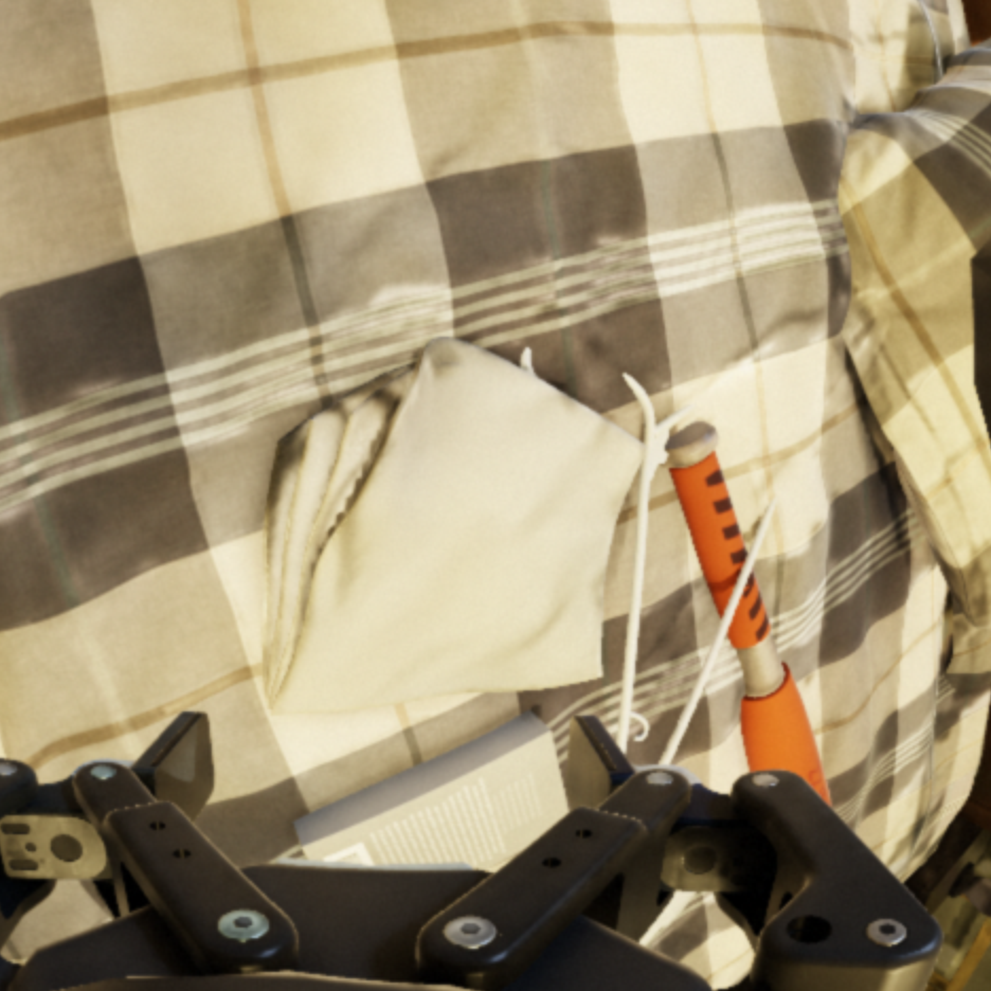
Question: sideways and vertical correction to aim the gripper at the point at column 79, row 49, in millimeters?
Answer: left by 155 mm and up by 264 mm

Question: Does the TCP fall short of the folded cloth seen at column 458, row 557 after 100 mm along its heading?
Answer: yes

Question: left/right + up/down from the gripper axis to the folded cloth seen at column 458, row 557
Answer in millimeters.
Answer: right by 30 mm and up by 17 mm

Question: Tell me the along-axis distance from the gripper's tips to the white clothes hanger seen at column 657, row 441. Answer in millimeters.
Answer: 263 mm

Question: For the fingertips to meet the point at column 773, row 490, what sideways, vertical and forward/back shift is required, in millimeters?
Answer: right by 275 mm, up by 44 mm and forward by 300 mm

Question: If the gripper moves 40 mm in the direction it points, is it still short of the point at column 79, row 49, or not?
Answer: yes

